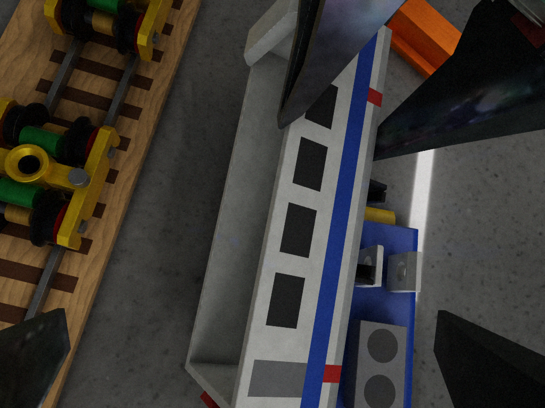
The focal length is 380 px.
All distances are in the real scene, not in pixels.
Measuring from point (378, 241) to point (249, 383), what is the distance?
0.134m

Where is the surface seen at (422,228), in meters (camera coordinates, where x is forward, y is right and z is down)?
(0.266, 0.105, 0.017)

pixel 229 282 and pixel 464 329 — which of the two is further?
pixel 229 282

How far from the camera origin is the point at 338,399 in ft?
0.701

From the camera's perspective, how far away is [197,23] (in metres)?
0.274

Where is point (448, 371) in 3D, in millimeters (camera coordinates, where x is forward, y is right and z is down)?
(77, 35, 34)

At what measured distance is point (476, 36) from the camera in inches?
6.06

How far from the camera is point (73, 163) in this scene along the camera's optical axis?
0.205 m

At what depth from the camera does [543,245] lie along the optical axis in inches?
11.01

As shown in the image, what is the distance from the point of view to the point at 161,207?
23.9 centimetres

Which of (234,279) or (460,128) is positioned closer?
(460,128)

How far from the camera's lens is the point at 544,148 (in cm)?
30.1

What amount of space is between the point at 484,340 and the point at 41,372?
0.269ft

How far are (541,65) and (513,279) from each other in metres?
0.190

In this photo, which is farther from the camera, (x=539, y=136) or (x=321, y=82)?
(x=539, y=136)

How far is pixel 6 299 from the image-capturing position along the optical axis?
0.670ft

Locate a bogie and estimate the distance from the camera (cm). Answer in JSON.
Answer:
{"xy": [96, 144], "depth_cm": 20.1}

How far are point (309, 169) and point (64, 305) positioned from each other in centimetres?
15.6
